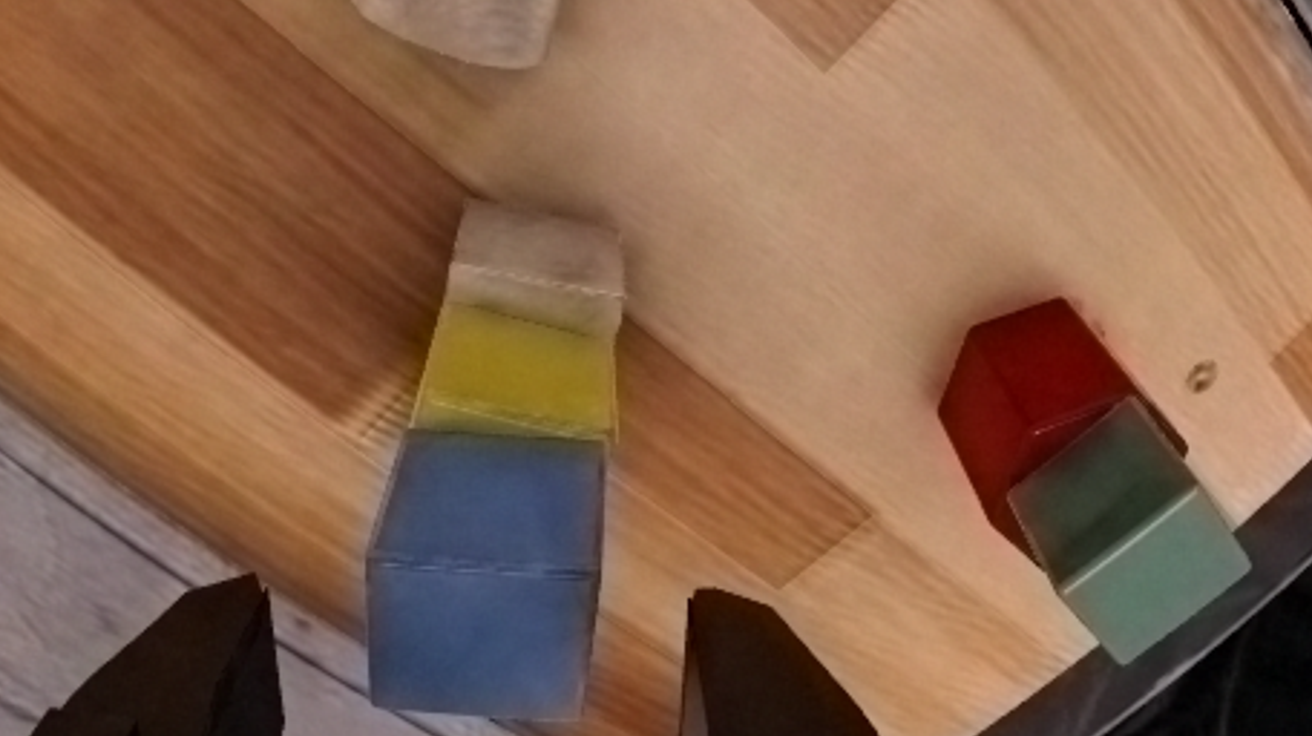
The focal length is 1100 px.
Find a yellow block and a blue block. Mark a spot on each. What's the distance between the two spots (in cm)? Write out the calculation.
Yellow block: pixel (499, 357), depth: about 16.5 cm
Blue block: pixel (464, 536), depth: about 13.2 cm
Gap in the image plane: about 1.8 cm
Depth gap = 16.5 - 13.2 = 3.3 cm
Straight-line distance = sqrt(gap in the image plane^2 + depth gap^2) = sqrt(1.8^2 + 3.3^2) = 3.8 cm
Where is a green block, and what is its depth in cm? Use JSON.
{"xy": [1135, 550], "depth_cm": 15.3}
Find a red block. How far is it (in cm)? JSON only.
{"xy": [1034, 380], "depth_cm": 18.9}
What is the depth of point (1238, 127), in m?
0.196
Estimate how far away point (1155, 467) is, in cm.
15.8
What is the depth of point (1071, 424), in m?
0.177
